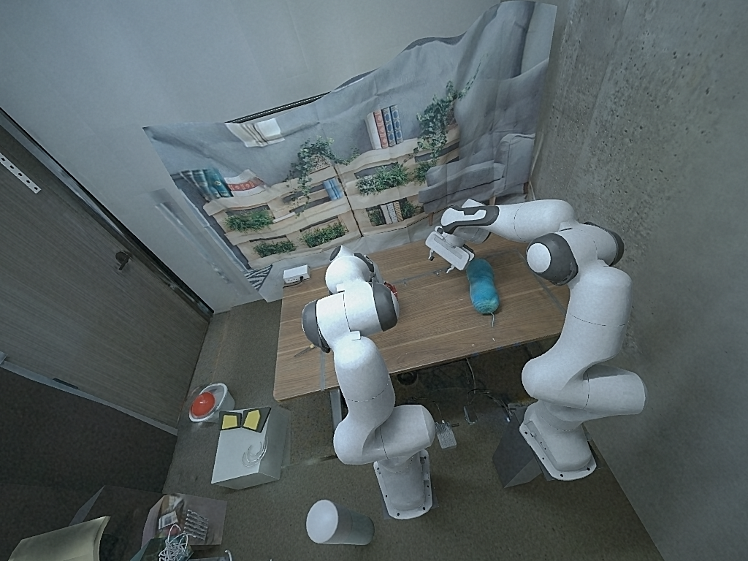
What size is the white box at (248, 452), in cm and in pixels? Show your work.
Physical span ≈ 46.4 cm
Edge pixels: (245, 487), (254, 408)
Span in pixels = √((254 − 245)² + (487 − 408)²) = 80 px
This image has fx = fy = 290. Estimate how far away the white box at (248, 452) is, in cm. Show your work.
Distance from the camera = focal length × physical span / span in pixels = 290 × 46.4 / 80 = 168.2 cm
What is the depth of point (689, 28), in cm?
75.0
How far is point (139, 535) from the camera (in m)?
1.397
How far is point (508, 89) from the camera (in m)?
1.182
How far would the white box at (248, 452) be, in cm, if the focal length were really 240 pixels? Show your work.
Distance from the camera = focal length × physical span / span in pixels = 240 × 46.4 / 80 = 139.2 cm
